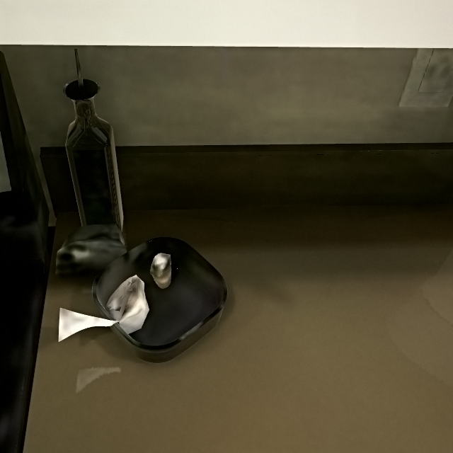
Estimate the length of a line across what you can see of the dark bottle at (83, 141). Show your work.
True size ≈ 5.5 cm
Opposite edges: (65, 144), (113, 138)
Apparent size = √((113 - 65)² + (144 - 138)²) = 48 px
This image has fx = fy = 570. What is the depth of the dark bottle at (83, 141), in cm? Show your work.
Depth = focal length · true size / apparent size = 570 · 5.5 / 48 = 65.3 cm
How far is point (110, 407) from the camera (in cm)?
60.9
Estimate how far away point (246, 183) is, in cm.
77.1
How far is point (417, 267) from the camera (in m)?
0.76
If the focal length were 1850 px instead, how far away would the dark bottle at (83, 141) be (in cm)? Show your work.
Depth = focal length · true size / apparent size = 1850 · 5.5 / 48 = 212.0 cm
